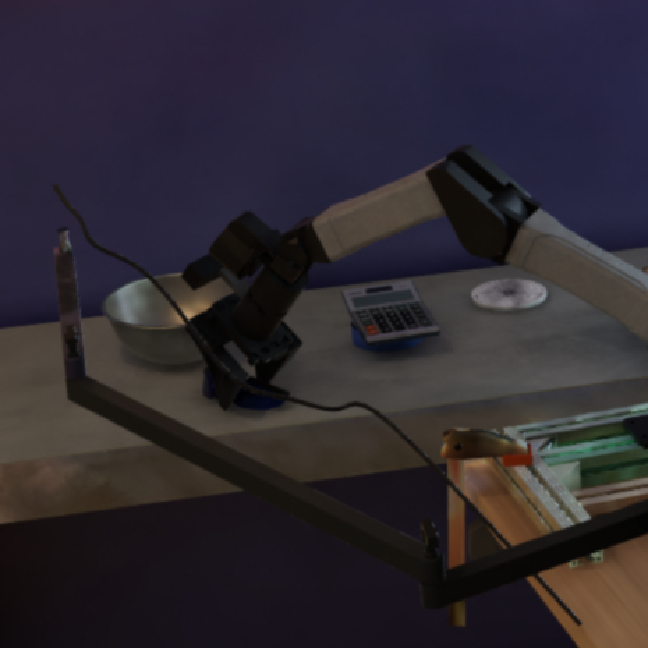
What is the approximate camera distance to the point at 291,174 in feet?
11.794

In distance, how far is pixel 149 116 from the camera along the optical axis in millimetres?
3524

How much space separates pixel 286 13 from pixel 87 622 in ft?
3.105

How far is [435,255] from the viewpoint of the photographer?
3.681 metres

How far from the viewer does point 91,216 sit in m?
3.560

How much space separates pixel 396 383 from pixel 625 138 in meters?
0.600

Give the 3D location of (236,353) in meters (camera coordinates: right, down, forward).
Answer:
(-0.117, 0.039, 3.443)

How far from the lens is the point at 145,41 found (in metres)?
3.485

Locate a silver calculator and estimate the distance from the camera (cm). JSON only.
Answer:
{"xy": [389, 305], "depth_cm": 344.5}

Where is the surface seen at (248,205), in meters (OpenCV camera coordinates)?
(-0.105, -0.165, 3.599)

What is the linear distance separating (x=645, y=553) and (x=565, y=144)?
100.6 cm

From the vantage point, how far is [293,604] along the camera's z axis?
3.838m

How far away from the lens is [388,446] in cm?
325.2

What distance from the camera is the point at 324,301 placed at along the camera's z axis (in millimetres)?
3594
